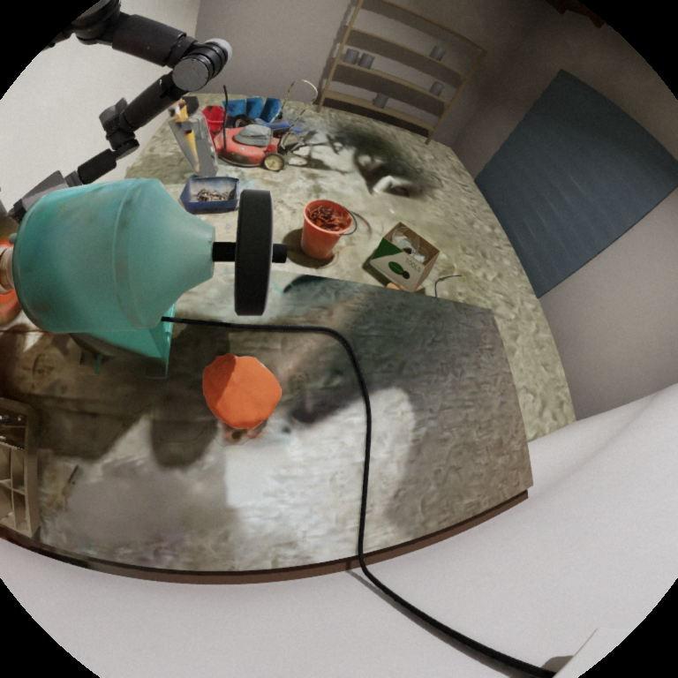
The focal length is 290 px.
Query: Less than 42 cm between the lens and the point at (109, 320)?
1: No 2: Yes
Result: 2
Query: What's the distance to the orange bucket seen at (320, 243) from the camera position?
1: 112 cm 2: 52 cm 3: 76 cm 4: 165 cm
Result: 4
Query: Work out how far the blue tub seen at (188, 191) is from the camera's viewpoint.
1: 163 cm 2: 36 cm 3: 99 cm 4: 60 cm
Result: 1
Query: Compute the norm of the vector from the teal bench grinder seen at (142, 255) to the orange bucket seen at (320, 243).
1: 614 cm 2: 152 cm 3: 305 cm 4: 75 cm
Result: 2
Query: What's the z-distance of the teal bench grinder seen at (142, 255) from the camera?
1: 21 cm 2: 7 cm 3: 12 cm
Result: 1
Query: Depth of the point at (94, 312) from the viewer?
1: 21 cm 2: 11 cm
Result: 1
